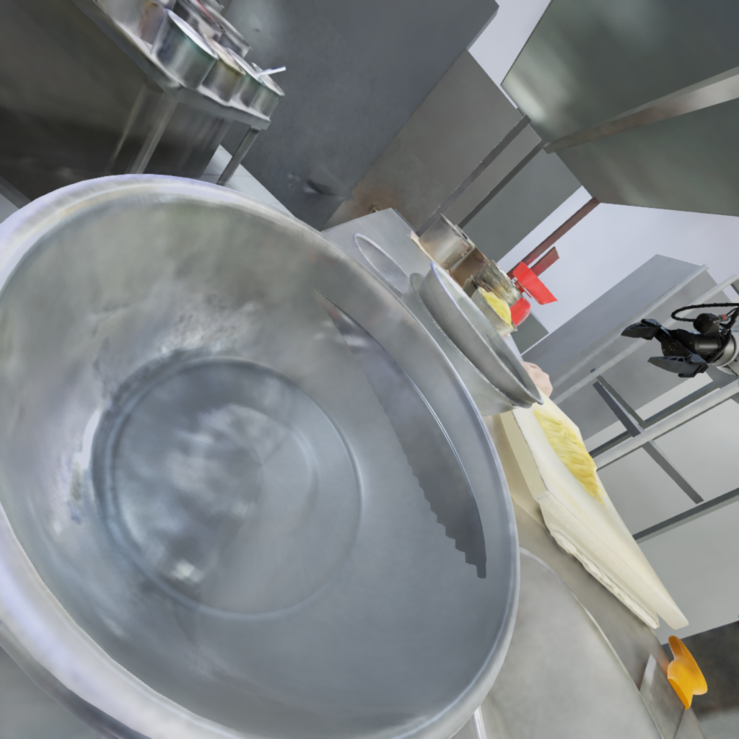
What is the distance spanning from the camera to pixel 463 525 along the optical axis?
203 mm

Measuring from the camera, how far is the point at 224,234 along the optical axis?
0.645ft

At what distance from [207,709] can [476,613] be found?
0.346 ft

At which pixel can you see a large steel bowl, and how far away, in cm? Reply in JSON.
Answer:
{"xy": [468, 337], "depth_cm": 39.5}

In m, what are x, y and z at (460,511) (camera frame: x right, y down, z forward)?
(0.051, 0.079, 0.211)

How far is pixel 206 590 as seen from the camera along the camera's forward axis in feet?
0.496

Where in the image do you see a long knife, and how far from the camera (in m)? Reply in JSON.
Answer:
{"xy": [683, 671], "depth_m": 0.434}

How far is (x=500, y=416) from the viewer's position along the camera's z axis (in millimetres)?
628

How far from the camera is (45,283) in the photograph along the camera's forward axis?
0.117m

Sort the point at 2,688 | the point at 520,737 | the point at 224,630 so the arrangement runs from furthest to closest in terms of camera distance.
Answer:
the point at 520,737
the point at 224,630
the point at 2,688

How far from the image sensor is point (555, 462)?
1.916 ft

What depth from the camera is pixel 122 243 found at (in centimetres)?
15.0

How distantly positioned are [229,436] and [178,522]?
1.96 inches

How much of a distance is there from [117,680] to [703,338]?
1.014 meters

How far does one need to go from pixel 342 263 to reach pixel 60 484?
180 mm

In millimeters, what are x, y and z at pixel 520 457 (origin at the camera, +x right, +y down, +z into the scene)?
(206, 120, 513)

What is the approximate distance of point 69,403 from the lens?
0.455 feet

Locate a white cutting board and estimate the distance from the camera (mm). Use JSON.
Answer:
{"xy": [589, 515], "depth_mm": 508}

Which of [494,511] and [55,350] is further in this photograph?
[494,511]

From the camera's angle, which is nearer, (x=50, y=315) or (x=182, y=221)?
(x=50, y=315)
